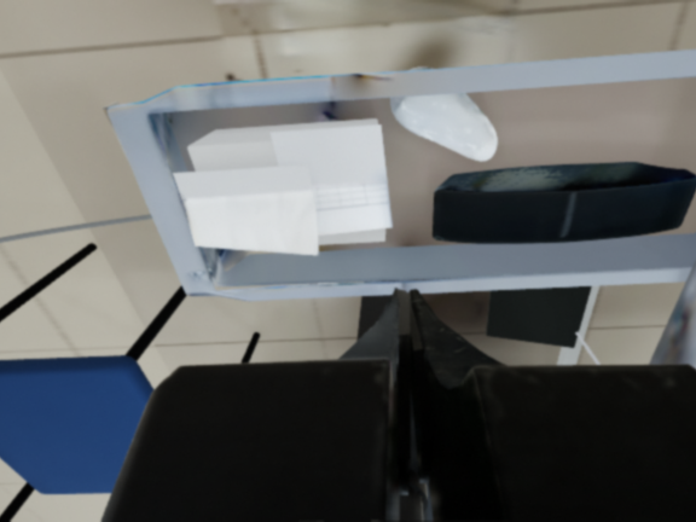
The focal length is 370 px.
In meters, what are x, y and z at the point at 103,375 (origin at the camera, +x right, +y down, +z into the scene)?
(-0.392, 0.185, 0.643)

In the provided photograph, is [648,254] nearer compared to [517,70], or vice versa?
[517,70]

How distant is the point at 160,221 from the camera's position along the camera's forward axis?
0.714ft

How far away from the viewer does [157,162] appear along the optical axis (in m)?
0.198

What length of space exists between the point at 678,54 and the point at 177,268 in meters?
0.275

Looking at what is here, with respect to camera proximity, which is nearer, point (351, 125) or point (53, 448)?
point (351, 125)

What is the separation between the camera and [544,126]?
0.202 m

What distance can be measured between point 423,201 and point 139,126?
6.21 inches

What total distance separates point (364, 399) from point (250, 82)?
0.175m

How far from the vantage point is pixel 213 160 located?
19.8 centimetres

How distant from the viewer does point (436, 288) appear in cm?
22.3

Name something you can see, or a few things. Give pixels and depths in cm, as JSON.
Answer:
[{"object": "plain white box", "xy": [245, 212], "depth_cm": 20.3}, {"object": "chair", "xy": [45, 438], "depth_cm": 76.1}, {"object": "lined white box", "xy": [335, 158], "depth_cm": 18.8}, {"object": "long black case", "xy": [532, 207], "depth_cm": 20.7}]

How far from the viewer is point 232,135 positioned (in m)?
0.206

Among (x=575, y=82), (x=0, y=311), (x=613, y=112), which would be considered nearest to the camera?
(x=575, y=82)

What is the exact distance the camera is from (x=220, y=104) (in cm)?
17.9

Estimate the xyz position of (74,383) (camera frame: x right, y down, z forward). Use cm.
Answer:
(-44.8, 20.3, 66.2)

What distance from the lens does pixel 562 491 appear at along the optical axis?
0.024 m

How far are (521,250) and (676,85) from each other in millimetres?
119
